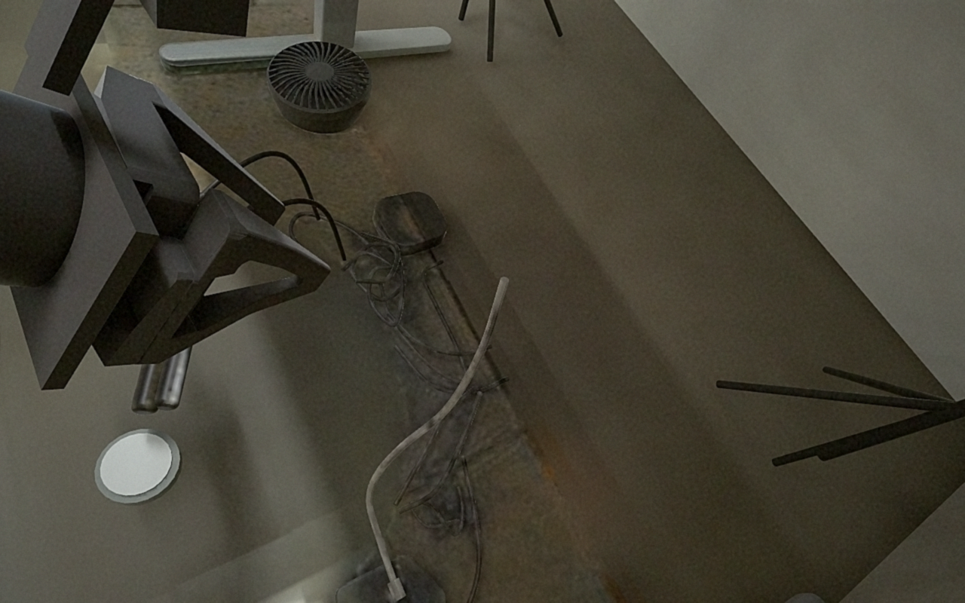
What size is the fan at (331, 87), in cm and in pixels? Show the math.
Physical size: about 20.1 cm
Opposite edges: (268, 87), (371, 87)
Size in pixels = 371 - 268 = 103 px
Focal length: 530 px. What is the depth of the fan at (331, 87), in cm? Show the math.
Distance from the camera = focal length * physical size / size in pixels = 530 * 20.1 / 103 = 103.4 cm
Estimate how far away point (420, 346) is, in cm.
93.4
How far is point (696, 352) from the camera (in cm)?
111.7
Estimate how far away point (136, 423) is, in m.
0.743
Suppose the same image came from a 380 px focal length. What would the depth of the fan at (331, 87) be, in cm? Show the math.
Distance from the camera = focal length * physical size / size in pixels = 380 * 20.1 / 103 = 74.2 cm
